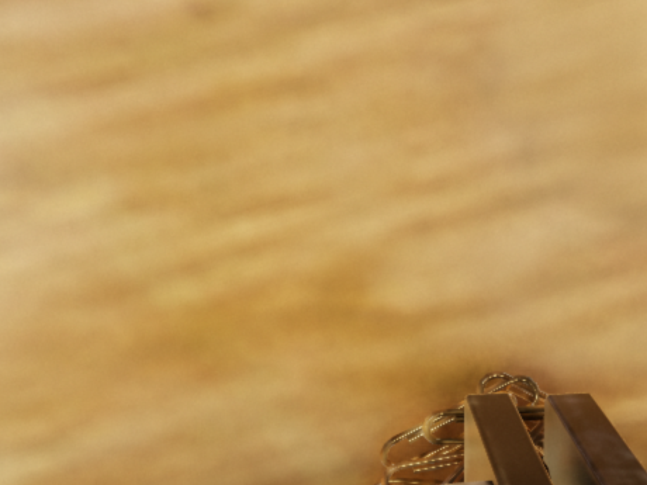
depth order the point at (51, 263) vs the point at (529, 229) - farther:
the point at (529, 229)
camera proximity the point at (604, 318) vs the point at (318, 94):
the point at (318, 94)
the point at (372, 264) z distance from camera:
16.6 cm
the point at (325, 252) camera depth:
16.3 cm
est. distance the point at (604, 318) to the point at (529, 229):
2.3 cm
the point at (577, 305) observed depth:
18.0 cm
